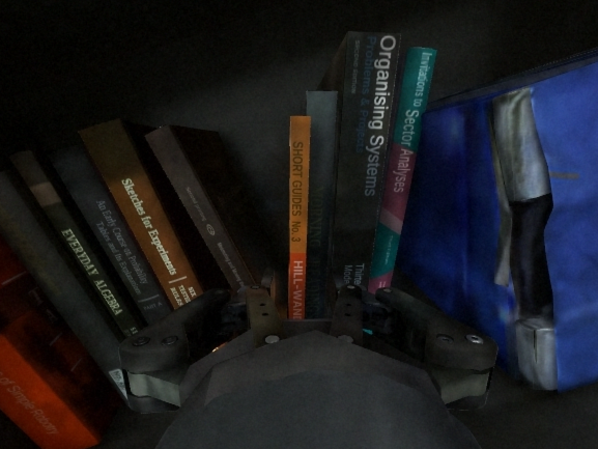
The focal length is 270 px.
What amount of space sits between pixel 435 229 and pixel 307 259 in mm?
111

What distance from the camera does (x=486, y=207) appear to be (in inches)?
6.31

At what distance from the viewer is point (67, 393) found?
213 millimetres

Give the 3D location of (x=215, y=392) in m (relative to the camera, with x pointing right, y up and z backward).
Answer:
(-0.016, -0.032, -0.048)

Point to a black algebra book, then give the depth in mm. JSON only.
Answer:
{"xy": [68, 211], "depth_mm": 206}

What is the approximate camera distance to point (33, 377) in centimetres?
19.6

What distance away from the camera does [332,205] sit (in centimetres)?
21.7

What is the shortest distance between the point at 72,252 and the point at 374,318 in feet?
0.78

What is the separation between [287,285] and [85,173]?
26.8 centimetres

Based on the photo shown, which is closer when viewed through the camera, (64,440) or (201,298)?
(201,298)

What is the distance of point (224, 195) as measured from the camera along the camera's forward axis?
0.906ft

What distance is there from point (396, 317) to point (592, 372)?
13.9cm

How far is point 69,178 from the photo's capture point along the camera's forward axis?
0.673 ft

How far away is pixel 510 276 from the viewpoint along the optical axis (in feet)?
0.53

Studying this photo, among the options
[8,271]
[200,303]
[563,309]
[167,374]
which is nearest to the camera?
[167,374]

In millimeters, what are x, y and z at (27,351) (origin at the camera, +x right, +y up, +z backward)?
(-211, -99, -197)

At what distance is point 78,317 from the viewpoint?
219 millimetres

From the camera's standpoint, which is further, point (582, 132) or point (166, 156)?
point (166, 156)

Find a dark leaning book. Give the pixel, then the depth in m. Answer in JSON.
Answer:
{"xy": [196, 162], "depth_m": 0.238}
